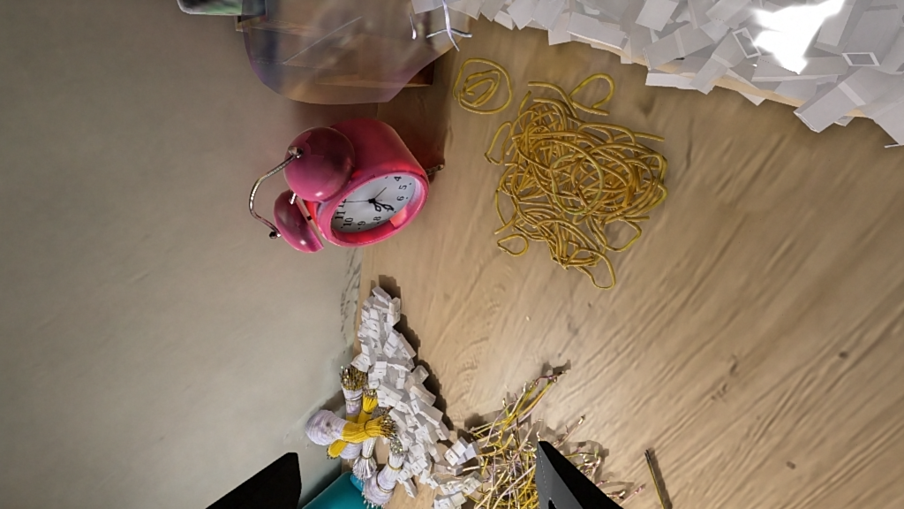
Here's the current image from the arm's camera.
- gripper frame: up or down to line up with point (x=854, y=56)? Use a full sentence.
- In the end effector's frame, the vertical direction toward point (x=854, y=56) is up.
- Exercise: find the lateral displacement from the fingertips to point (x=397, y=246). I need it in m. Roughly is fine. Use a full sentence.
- Measured left/right from the fingertips, point (x=397, y=246) sits 0.04 m to the left.
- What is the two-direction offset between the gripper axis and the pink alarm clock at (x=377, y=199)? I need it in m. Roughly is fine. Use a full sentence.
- The in-plane displacement from the gripper axis to the pink alarm clock at (x=377, y=199) amounts to 0.05 m to the left and 0.06 m up.
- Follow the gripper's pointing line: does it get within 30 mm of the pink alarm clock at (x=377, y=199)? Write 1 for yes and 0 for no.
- 0
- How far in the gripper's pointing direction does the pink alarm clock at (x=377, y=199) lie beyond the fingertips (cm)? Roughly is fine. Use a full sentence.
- Along where the gripper points, the separation between its tips and the pink alarm clock at (x=377, y=199) is 19 cm.
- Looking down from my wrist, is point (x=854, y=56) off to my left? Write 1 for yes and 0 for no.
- 0
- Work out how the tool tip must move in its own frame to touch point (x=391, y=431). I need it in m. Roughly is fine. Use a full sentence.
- In the end effector's own frame, reaching point (x=391, y=431) takes a move of 0.06 m to the left, 0.22 m down and 0.27 m forward.
